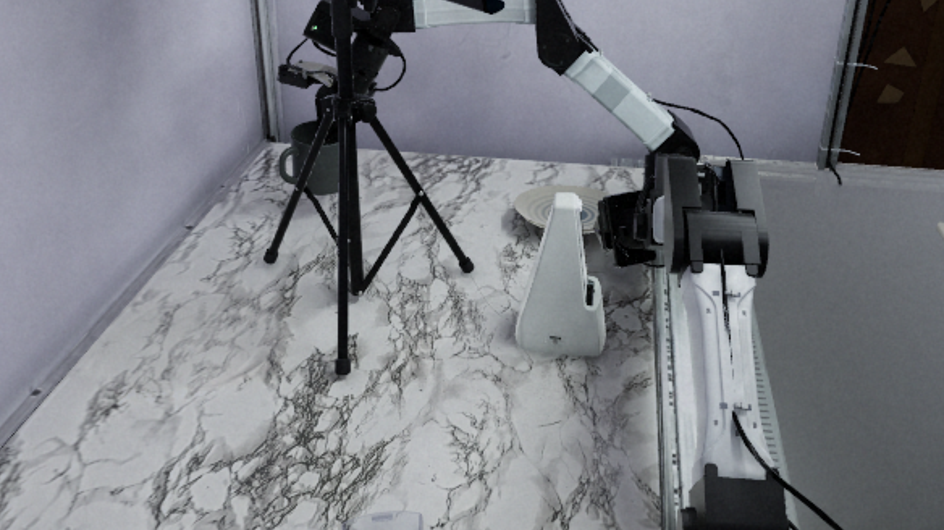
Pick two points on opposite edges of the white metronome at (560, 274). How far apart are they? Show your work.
Real size ~ 20.7 cm
Edges: (560, 192), (560, 353)
Apparent size = 353 - 192 = 161 px
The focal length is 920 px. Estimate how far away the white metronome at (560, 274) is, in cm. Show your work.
Depth = focal length * real size / apparent size = 920 * 20.7 / 161 = 118.3 cm
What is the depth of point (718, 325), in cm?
82.7
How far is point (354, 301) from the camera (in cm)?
125.5
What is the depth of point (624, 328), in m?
1.210
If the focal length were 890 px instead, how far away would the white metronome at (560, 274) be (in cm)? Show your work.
Depth = focal length * real size / apparent size = 890 * 20.7 / 161 = 114.4 cm
